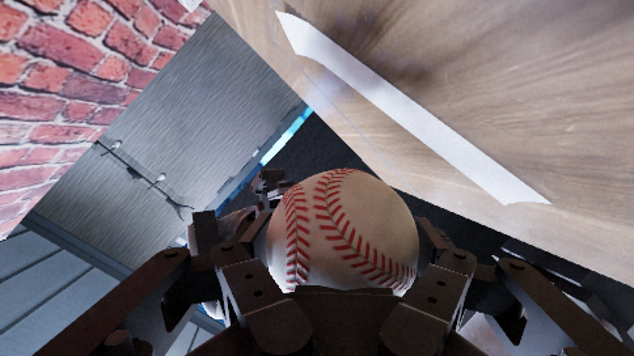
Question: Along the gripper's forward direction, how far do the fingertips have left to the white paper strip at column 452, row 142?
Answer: The approach depth from the fingertips to the white paper strip at column 452, row 142 is about 17.3 cm.

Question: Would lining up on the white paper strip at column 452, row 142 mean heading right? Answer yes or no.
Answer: yes

